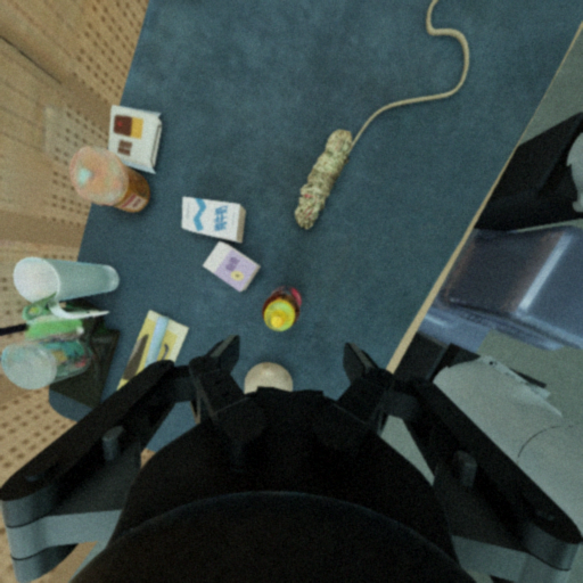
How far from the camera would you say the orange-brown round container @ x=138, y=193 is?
Around 335 millimeters.

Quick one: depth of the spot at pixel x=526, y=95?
Around 320 millimeters.

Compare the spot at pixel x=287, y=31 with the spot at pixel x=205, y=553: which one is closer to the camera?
The spot at pixel x=205, y=553.

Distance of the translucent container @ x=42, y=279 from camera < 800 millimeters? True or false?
True.

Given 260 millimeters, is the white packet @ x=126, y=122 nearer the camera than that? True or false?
False.

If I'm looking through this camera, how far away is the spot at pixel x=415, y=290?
Around 374 millimeters.

